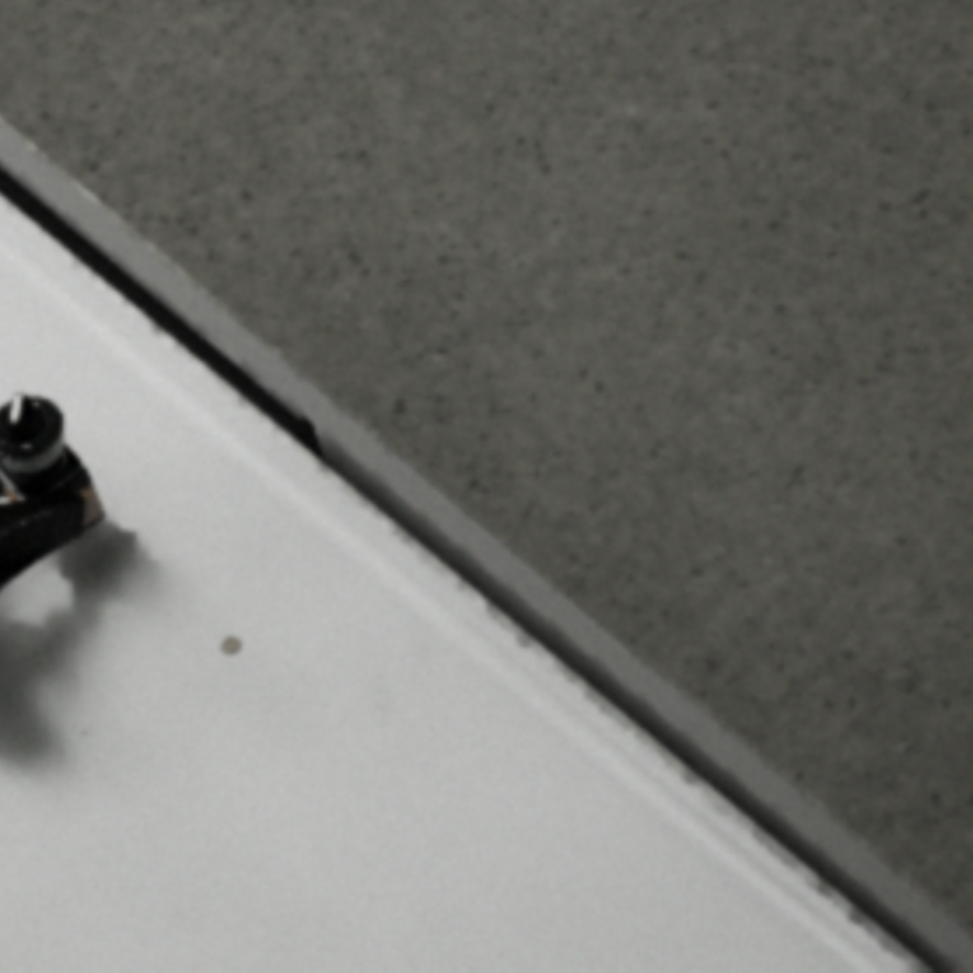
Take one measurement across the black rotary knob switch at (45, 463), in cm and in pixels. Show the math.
Actual size ≈ 3.2 cm
Opposite edges: (3, 484), (73, 451)
Size in pixels = √((73 − 3)² + (484 − 451)²) = 77 px
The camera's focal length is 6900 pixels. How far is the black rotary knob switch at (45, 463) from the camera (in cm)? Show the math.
Distance = focal length × actual size ÷ size in pixels = 6900 × 3.2 ÷ 77 = 286.8 cm
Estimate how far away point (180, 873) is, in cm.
276.3
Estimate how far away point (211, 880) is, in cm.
275.7
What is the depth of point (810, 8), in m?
2.862
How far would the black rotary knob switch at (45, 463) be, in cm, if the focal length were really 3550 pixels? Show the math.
Distance = focal length × actual size ÷ size in pixels = 3550 × 3.2 ÷ 77 = 147.5 cm
